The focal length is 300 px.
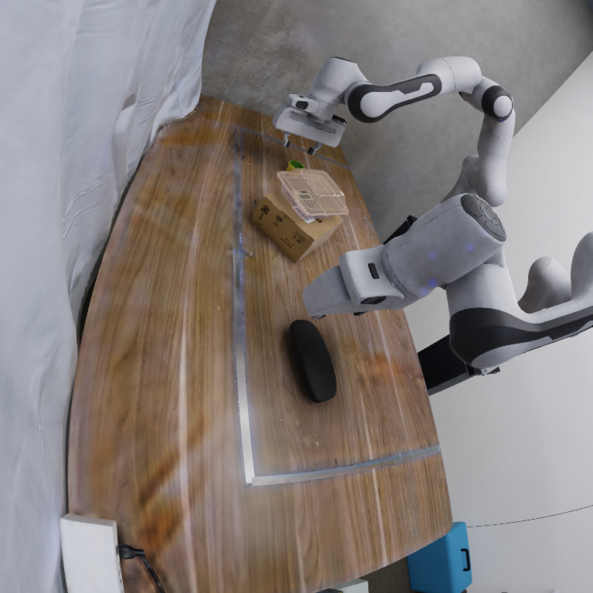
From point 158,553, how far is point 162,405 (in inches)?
8.83

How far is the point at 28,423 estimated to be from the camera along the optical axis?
187 millimetres

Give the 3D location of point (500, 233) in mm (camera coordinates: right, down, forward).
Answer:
(220, -68, 266)

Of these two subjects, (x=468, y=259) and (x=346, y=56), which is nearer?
(x=468, y=259)

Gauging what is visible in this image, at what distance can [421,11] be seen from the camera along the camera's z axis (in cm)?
70.8

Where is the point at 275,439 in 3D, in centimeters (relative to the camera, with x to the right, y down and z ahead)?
(-3.4, 23.2, 44.7)

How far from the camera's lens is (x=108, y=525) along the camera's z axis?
9.25 inches

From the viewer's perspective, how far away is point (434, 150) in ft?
4.263

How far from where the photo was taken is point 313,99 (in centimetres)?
64.9

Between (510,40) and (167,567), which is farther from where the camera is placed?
(510,40)

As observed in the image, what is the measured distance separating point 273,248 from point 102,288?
38.1 cm

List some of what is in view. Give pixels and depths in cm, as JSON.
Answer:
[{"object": "brown cardboard packing box", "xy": [285, 229], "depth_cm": 64.3}, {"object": "clear clamshell container", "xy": [310, 198], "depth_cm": 59.0}, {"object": "black glasses case", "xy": [317, 367], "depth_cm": 51.4}, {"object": "white power box", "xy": [96, 569], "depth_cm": 19.0}]

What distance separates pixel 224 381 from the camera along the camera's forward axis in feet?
1.518

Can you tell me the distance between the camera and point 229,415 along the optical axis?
0.436m

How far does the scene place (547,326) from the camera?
264 mm

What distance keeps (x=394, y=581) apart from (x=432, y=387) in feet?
4.173

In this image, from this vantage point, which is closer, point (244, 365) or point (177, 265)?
point (244, 365)

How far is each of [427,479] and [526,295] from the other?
0.555 m
